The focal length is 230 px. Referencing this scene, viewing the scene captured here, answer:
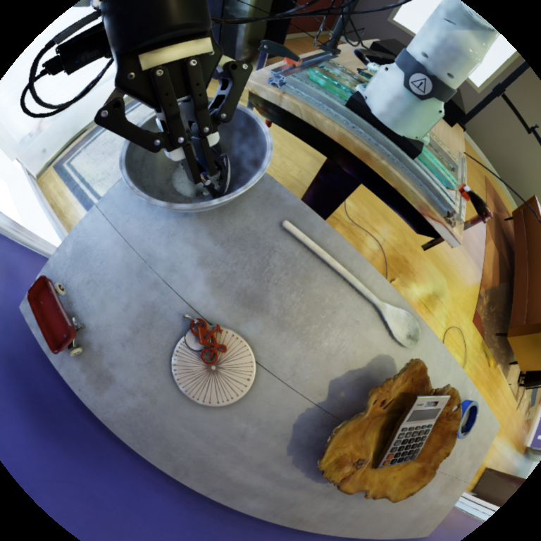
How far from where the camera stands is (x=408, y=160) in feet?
1.113

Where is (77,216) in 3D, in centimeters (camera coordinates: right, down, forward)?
(-108.3, -30.3, 93.3)

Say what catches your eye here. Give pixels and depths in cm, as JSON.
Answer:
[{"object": "calculator", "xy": [401, 437], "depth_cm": 24.3}, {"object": "red toy wagon", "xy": [40, 306], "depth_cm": 19.6}, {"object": "long handled utensil", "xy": [402, 332], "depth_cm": 31.8}, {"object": "red key chain", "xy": [201, 335], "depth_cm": 24.6}]

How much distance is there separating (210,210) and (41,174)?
5.669 ft

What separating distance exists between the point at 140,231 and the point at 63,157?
160.2 centimetres

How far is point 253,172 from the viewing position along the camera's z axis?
28.9 centimetres

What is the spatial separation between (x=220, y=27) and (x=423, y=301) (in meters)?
2.326

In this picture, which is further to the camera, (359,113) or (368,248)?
(368,248)

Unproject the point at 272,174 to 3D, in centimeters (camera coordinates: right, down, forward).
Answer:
(1.0, -54.8, 122.1)

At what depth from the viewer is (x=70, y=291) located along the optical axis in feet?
0.769

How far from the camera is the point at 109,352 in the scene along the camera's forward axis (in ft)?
0.761

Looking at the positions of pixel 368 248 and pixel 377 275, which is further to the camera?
pixel 368 248

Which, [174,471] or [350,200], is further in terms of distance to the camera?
[350,200]

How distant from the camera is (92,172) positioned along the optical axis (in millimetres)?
994

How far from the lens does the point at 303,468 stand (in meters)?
0.244

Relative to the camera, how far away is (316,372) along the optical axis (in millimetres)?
282

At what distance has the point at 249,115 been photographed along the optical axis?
0.269 metres

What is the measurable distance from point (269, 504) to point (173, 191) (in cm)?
49.9
